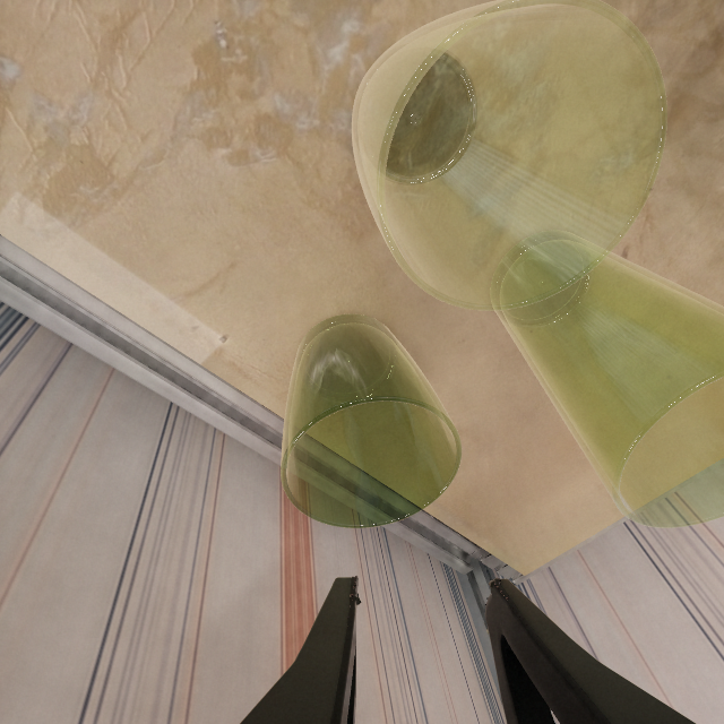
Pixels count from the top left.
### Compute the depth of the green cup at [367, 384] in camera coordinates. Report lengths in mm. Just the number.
198

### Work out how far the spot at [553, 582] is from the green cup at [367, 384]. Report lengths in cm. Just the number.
40

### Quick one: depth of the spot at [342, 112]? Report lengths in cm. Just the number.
21

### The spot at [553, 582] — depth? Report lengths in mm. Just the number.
477

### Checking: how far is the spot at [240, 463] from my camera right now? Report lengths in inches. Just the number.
14

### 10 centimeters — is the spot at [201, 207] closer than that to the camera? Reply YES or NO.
NO

